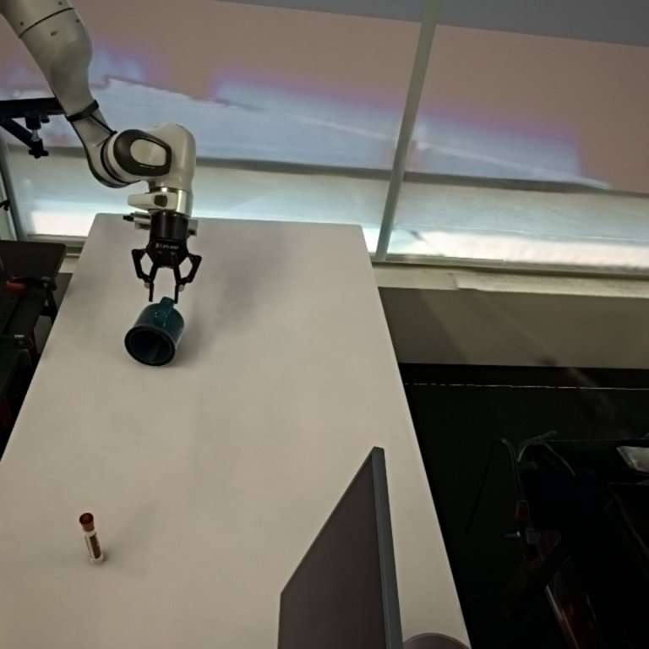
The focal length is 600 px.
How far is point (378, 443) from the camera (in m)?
1.160
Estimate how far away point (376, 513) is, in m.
0.495
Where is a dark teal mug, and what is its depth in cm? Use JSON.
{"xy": [153, 323], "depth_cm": 119.1}
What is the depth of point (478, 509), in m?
2.064
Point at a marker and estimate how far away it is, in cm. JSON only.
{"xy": [90, 540], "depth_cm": 87.1}
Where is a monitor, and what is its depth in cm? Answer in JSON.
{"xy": [363, 613], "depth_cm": 46.7}
